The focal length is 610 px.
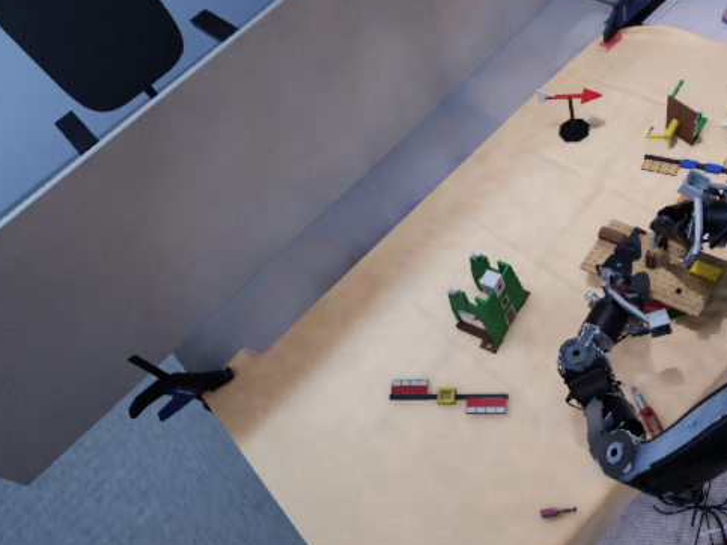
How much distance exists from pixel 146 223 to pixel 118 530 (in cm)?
130.8

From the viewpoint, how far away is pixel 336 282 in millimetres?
1330

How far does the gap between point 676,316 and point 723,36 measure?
729 millimetres

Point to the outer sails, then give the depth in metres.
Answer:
(500,401), 1.034 metres

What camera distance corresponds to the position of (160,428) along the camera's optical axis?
221.7cm

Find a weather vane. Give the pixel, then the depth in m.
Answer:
(572, 130), 1.299 m

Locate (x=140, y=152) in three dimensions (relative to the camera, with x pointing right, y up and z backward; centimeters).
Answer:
(-38.4, 20.9, -112.5)

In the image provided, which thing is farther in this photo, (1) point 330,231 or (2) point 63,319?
(1) point 330,231

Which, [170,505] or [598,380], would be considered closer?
[598,380]

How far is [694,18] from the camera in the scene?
135.3 centimetres

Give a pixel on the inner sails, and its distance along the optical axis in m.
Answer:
(664, 166), 1.166 m

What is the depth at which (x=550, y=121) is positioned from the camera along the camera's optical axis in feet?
4.425

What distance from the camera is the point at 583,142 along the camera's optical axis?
1.280 m

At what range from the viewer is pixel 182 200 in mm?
1222

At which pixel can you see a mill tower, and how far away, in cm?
(497, 291), 101.2 cm

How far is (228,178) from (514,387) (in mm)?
689

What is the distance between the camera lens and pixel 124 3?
222.2cm

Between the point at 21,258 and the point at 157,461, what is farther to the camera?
the point at 157,461

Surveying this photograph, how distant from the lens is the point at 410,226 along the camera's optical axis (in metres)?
1.336

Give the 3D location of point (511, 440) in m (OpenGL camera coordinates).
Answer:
(0.247, -0.281, -0.999)

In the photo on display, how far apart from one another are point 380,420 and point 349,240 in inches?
17.27
